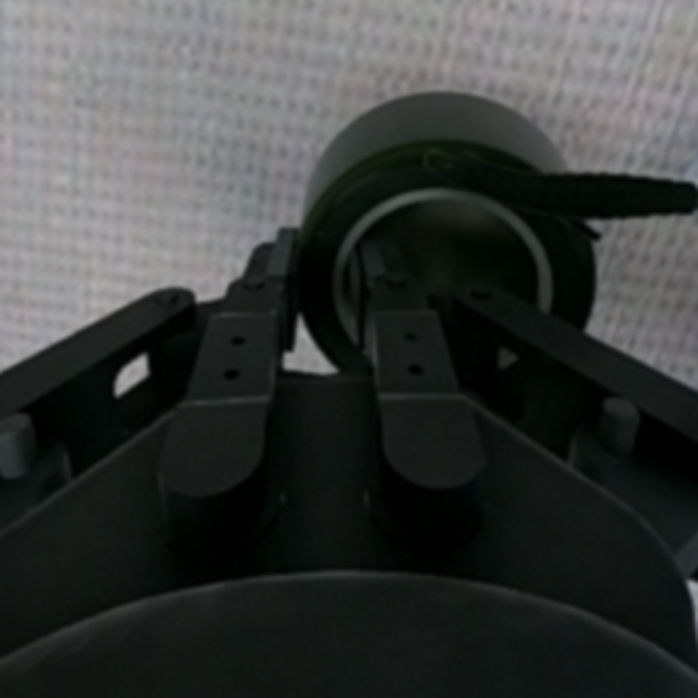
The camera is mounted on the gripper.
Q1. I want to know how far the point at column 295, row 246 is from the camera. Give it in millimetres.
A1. 138 mm.

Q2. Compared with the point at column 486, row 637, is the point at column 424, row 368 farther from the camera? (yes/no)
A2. Yes.

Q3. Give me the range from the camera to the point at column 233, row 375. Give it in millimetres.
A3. 84 mm.

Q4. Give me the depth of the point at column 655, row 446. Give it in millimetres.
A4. 85 mm.

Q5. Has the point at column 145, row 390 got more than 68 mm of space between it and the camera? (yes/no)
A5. Yes.

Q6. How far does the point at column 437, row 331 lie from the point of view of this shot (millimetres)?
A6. 92 mm.

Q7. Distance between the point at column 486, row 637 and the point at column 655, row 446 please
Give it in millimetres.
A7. 66 mm.

